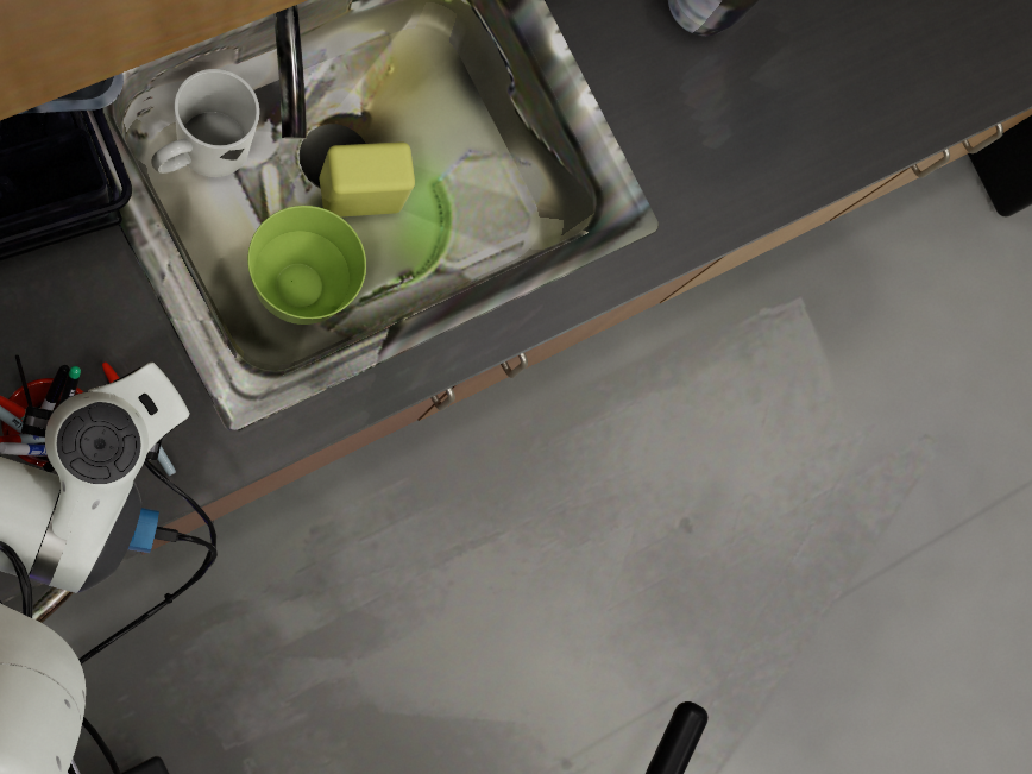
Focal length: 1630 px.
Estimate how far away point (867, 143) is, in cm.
211.1
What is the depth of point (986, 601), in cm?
304.7
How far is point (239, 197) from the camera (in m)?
2.032
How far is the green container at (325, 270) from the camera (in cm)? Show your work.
Physical span ≈ 14.0 cm
Edges: (280, 210), (332, 316)
Span in the image = √((332 - 280)² + (316 - 210)²) = 118 px
Distance = focal length × physical span / span in the image = 1630 × 14.0 / 118 = 193.4 cm
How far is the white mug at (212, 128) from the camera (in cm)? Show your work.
Physical span ≈ 9.1 cm
Edges: (174, 114), (250, 143)
Span in the image = √((250 - 174)² + (143 - 114)²) = 81 px
Distance = focal length × physical span / span in the image = 1630 × 9.1 / 81 = 183.1 cm
